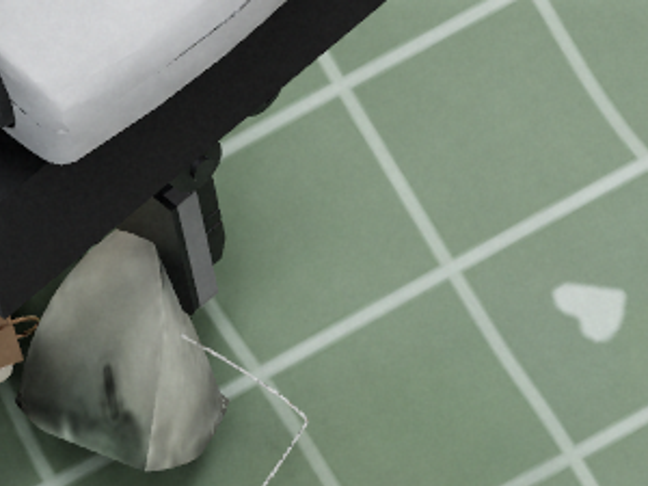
1. Width of the tea bag located at [113, 372] please.
Approx. 4 cm.
2. If I'm looking through this camera, how far away is the tea bag located at [113, 372]?
Approx. 73 cm.
